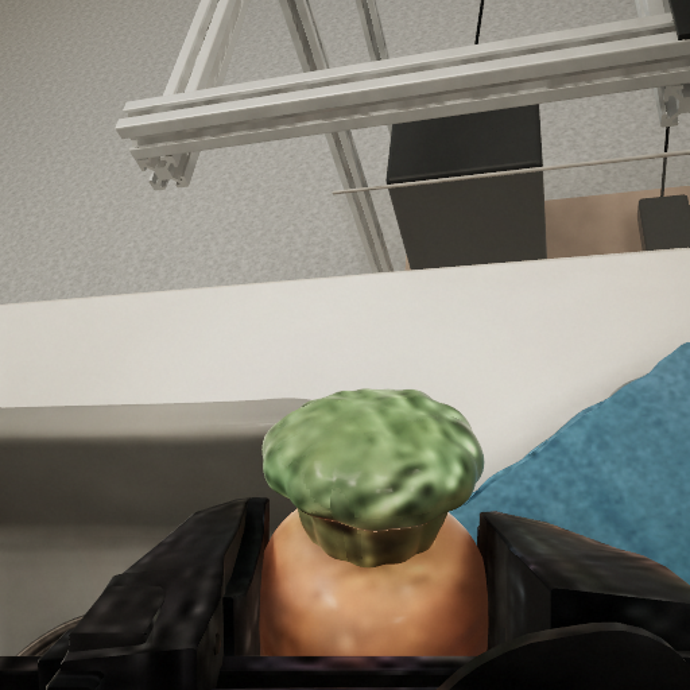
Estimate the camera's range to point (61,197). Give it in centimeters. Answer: 149.5
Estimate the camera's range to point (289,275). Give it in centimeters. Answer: 119.7
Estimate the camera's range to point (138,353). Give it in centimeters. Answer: 23.9
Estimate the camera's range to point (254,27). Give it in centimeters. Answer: 169.1
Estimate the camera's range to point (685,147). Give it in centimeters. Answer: 113.5
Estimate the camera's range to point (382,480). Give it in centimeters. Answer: 9.0
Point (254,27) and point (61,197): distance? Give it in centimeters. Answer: 61.3
